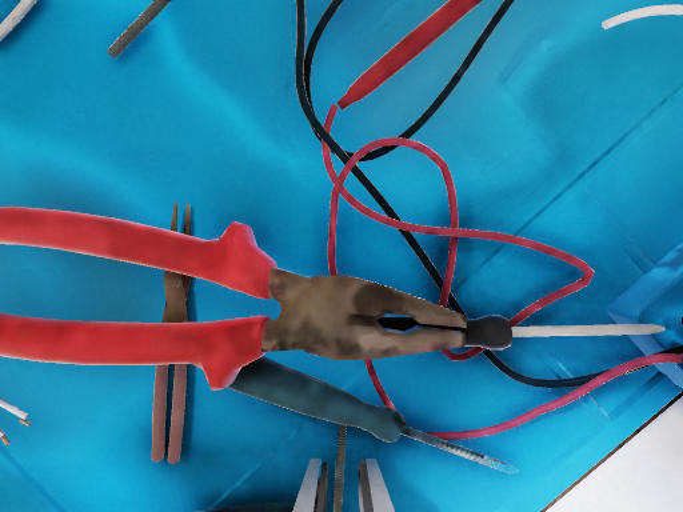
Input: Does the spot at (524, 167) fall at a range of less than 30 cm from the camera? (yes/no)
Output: Yes.
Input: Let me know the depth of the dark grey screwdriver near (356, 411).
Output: 13.4 cm.
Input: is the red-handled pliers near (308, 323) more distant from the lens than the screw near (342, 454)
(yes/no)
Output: No.
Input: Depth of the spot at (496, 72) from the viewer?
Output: 13.8 cm.
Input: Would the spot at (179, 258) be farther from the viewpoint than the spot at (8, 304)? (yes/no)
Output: No.
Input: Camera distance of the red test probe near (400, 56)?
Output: 12.9 cm.
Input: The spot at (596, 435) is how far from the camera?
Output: 14.1 cm.
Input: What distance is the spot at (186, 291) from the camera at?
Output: 14.1 cm.
